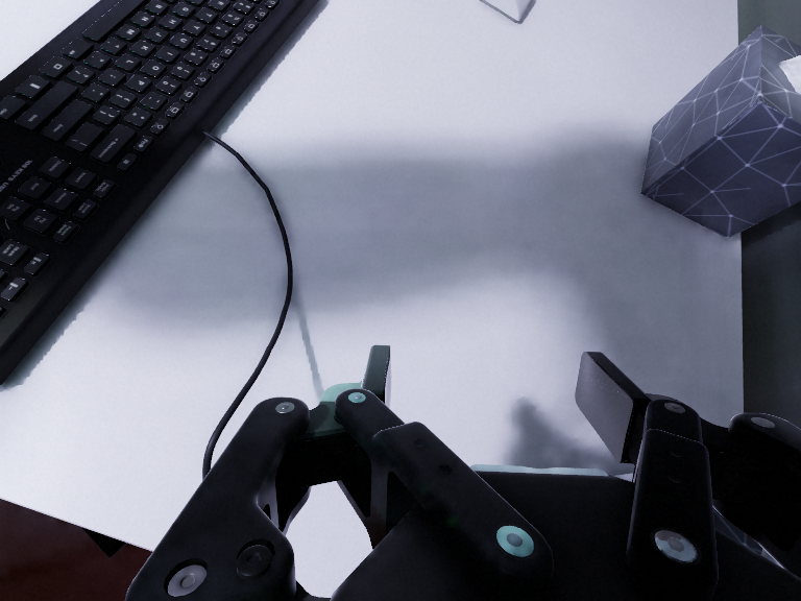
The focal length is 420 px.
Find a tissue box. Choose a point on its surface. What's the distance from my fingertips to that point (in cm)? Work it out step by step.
Where the fingertips would meet: pixel (480, 362), depth ≈ 16.8 cm
Tissue box: pixel (734, 117), depth ≈ 34.8 cm
Ahead = object depth - fingertip depth = 34.8 - 16.8 = 18.0 cm
Right of the fingertips ≈ 24.3 cm
Down from the fingertips ≈ -17.4 cm
Distance = √(ahead² + right² + down²) = √(18.0² + 24.3² + (-17.4)²) = 34.9 cm
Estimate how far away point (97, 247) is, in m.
0.28
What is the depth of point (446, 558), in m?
0.07
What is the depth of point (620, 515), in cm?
8.0
